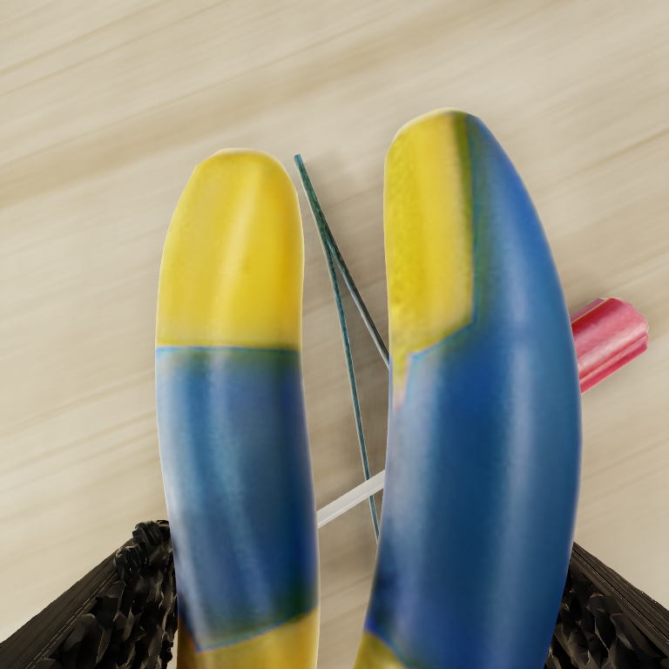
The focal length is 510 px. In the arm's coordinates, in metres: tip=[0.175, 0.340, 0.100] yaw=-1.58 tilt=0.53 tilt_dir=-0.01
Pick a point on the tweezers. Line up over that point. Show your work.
Tweezers: at (323, 234)
Going straight down, the gripper lands at: (345, 506)
Error right in the picture ≈ -0.005 m
Error up in the picture ≈ 0.064 m
Picture right, in the arm's axes = (cos(yaw), sin(yaw)) = (cos(-1.58), sin(-1.58)) = (-0.009, -1.000)
Picture up, in the arm's axes = (-sin(yaw), cos(yaw)) = (1.000, -0.009)
Move = error right * picture right + error up * picture up = -0.005 * (-0.009, -1.000) + 0.064 * (1.000, -0.009) = (0.064, 0.004) m
New position = tip + move = (0.175, 0.340) + (0.064, 0.004) = (0.239, 0.344) m
Distance to move = sqrt(0.064^2 + 0.004^2) = 0.064 m
Lined up to begin with (within 0.02 m)? 0.064 >= 0.02, so no
